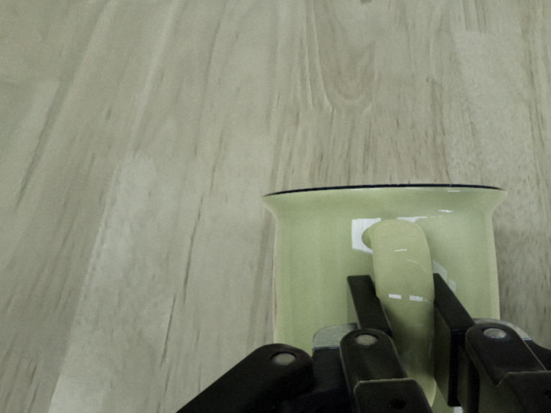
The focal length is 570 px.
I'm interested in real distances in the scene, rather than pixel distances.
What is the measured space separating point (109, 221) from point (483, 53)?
0.871ft

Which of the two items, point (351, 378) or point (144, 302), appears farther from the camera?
point (144, 302)

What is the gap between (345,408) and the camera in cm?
12.5

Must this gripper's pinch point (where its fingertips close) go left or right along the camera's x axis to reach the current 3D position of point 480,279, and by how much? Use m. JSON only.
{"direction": "right", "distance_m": 0.035}

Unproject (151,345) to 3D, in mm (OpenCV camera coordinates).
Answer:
(-65, 72, 301)

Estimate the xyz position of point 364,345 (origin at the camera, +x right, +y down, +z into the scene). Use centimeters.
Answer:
(1.9, 3.0, 12.1)

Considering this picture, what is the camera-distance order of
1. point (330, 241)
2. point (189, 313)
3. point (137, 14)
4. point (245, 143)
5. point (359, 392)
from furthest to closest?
point (137, 14)
point (245, 143)
point (189, 313)
point (330, 241)
point (359, 392)

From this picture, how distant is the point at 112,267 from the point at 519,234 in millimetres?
231

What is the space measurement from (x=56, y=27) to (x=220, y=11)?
11.1 centimetres

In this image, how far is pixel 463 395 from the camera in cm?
12.9

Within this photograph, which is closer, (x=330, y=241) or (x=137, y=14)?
(x=330, y=241)

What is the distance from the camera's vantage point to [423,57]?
1.238ft

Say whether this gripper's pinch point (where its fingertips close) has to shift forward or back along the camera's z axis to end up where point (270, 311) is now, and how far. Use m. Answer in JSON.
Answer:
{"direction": "forward", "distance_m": 0.137}

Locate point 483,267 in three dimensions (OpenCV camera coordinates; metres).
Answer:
(0.072, 0.021, 0.192)

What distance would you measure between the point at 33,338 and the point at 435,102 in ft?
0.89

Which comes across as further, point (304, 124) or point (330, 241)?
point (304, 124)

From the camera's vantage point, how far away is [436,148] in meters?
0.35

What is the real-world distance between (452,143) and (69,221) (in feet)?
0.77

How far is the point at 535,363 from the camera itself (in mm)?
110

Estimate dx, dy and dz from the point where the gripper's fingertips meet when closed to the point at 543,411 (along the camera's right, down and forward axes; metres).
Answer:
(0.008, 0.003, -0.081)

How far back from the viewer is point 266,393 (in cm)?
10.7

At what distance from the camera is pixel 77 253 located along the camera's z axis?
32.4cm

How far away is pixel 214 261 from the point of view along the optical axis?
31.9cm

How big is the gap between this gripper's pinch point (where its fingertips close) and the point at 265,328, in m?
0.14

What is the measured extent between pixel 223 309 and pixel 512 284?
0.16m

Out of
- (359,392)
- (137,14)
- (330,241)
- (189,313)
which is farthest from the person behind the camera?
(137,14)

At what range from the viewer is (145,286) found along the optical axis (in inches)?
12.38
